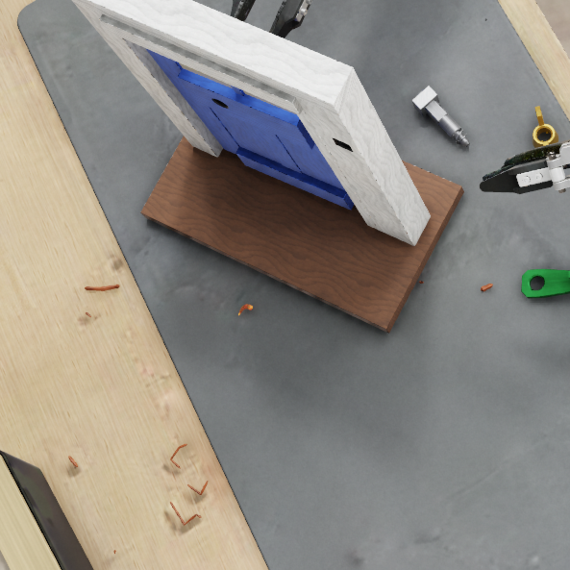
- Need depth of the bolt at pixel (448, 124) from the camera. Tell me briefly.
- 1.47m.
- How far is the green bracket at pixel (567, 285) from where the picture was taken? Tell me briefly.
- 1.40m or so.
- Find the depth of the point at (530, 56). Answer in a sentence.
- The camera is 1.48m from the point at (530, 56).
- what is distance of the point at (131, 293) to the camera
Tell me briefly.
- Close to 1.52m.
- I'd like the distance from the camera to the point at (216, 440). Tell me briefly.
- About 1.45m.
